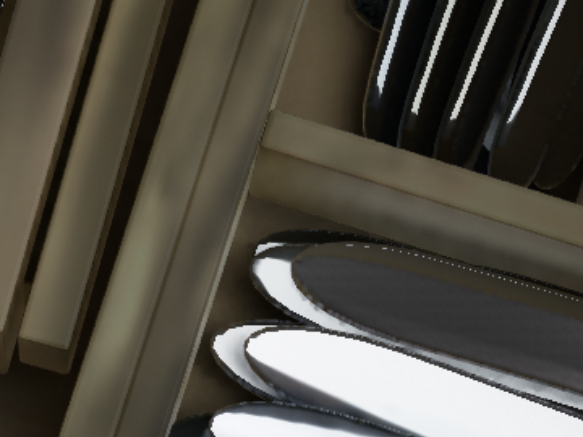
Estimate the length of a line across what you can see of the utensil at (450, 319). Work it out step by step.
Actual span ≈ 1.8 cm
Endpoints: (440, 355), (467, 264)
Span in pixels = sqrt((467 - 440)^2 + (355 - 264)^2) = 95 px
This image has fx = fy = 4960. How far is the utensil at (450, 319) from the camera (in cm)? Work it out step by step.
Depth = focal length * actual span / span in pixels = 4960 * 1.8 / 95 = 94.0 cm
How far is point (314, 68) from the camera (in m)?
0.931
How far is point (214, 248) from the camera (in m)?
0.868
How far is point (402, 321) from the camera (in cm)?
90.2
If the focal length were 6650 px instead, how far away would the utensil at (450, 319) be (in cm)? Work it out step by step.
Depth = focal length * actual span / span in pixels = 6650 * 1.8 / 95 = 126.0 cm
